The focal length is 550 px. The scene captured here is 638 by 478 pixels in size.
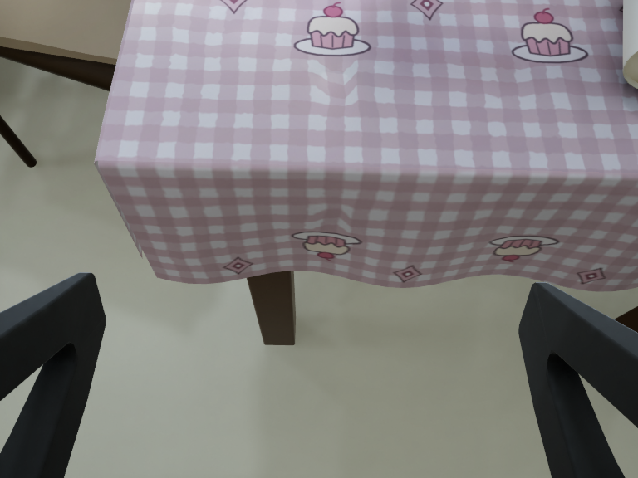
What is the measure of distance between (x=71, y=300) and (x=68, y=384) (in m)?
0.016

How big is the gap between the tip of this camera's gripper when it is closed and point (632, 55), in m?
0.358

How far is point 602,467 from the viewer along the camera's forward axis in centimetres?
9.6

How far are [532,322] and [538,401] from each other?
0.051 feet

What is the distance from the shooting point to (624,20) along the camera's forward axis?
396 mm

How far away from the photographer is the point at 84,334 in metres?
0.108

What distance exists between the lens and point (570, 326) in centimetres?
9.7

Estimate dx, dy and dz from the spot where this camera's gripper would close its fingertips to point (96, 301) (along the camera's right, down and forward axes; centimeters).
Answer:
(-4.5, 0.0, -0.3)

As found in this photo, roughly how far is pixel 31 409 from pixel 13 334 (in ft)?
0.077

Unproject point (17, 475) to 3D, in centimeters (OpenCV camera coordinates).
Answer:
(-5.1, 4.0, 9.3)

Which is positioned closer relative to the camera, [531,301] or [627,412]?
[627,412]

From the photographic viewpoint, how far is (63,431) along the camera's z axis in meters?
0.101

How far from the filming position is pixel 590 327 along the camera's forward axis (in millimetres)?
90

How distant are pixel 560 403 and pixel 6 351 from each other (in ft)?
0.309

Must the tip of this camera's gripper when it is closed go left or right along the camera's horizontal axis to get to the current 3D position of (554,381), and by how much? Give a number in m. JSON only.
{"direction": "right", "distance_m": 0.046}

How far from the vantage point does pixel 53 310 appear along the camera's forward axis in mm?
95

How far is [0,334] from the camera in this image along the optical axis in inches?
3.19

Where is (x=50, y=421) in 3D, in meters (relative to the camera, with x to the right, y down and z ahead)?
(-0.048, 0.032, 0.098)

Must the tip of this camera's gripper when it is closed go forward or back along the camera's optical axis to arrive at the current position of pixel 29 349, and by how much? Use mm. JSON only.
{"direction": "back", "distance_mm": 29}

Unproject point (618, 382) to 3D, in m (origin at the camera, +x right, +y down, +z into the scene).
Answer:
(0.045, 0.021, 0.083)

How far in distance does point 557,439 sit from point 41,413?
0.308ft

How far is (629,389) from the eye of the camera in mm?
80

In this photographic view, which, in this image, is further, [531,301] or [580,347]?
[531,301]

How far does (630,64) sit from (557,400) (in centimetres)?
36.4
